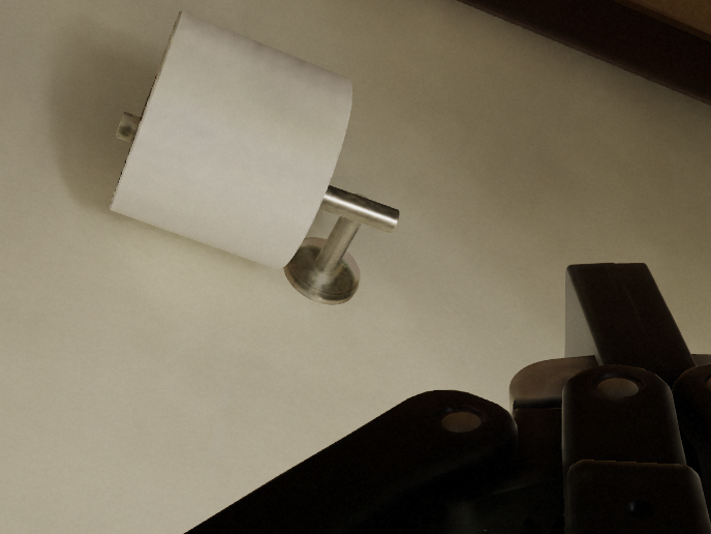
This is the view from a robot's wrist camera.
Input: need width of the toilet paper roll at x=224, y=139
I need it in inches.
Output: My estimate is 4.1 inches.
